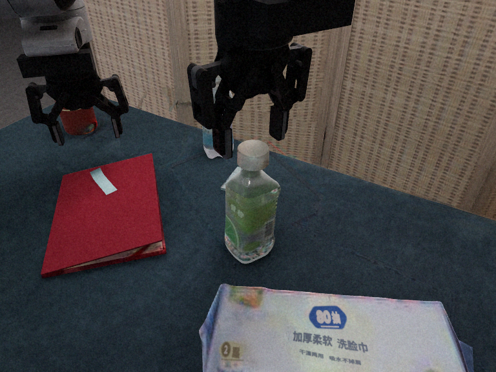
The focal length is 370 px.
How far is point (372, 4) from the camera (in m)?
1.04
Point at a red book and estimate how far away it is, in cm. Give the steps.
Position in the image: (92, 217)
Edge pixels: (51, 224), (159, 203)
Apparent span = sqrt((159 - 51)**2 + (224 - 203)**2) = 110 px
Actual span ~ 16.1 cm
Distance = focal length * actual span / apparent span = 370 * 16.1 / 110 = 54.2 cm
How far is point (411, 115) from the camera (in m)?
1.11
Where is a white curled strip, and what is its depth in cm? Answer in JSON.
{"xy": [96, 173], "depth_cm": 62.3}
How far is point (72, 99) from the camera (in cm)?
58.8
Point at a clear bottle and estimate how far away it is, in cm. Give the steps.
Position in the image: (255, 239)
Edge pixels: (225, 214), (275, 218)
Apparent span = sqrt((275 - 225)**2 + (218 - 214)**2) = 50 px
Actual span ~ 6.6 cm
Distance = focal length * actual span / apparent span = 370 * 6.6 / 50 = 48.8 cm
